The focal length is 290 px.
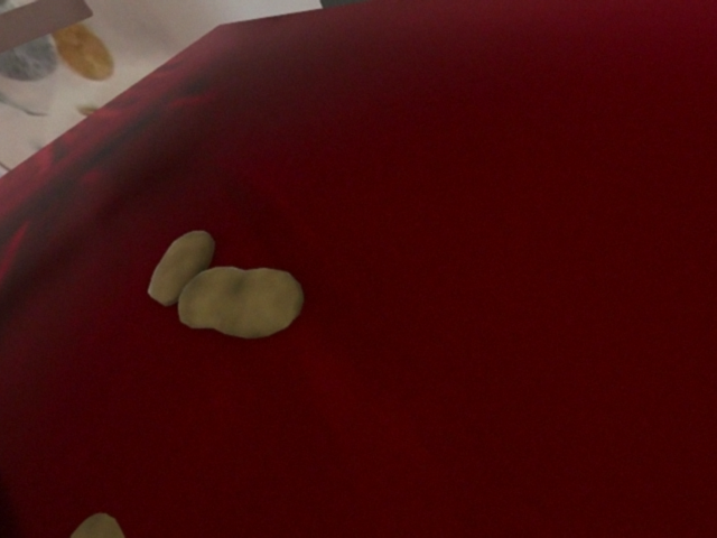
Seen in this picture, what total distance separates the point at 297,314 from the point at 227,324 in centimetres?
1.9

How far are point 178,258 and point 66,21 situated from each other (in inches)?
4.68

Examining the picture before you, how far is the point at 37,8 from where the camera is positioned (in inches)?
4.36

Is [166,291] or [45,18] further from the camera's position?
[45,18]

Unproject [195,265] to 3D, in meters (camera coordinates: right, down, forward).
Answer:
(-0.054, -0.001, 0.090)

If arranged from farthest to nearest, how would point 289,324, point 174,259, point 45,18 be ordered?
point 45,18
point 174,259
point 289,324

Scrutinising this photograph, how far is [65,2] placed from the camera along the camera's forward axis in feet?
0.379

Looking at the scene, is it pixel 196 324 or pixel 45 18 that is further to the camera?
pixel 45 18

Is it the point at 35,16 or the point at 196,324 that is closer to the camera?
the point at 196,324

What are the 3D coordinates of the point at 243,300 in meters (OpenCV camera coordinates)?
(-0.031, 0.008, 0.073)

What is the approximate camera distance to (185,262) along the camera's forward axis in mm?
90

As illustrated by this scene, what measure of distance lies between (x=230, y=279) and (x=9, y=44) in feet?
0.443

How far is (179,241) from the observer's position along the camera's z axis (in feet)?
0.322

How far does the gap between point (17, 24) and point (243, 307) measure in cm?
14.9

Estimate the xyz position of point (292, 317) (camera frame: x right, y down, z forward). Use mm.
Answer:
(-18, 12, 68)

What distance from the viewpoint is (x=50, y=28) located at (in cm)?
11.5

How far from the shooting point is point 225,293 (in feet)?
0.254

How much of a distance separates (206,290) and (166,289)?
18mm

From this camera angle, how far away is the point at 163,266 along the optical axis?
0.092 m

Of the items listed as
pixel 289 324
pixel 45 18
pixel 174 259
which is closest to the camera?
pixel 289 324

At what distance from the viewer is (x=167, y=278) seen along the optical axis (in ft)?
0.291

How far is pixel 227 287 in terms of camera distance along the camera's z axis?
0.079 meters
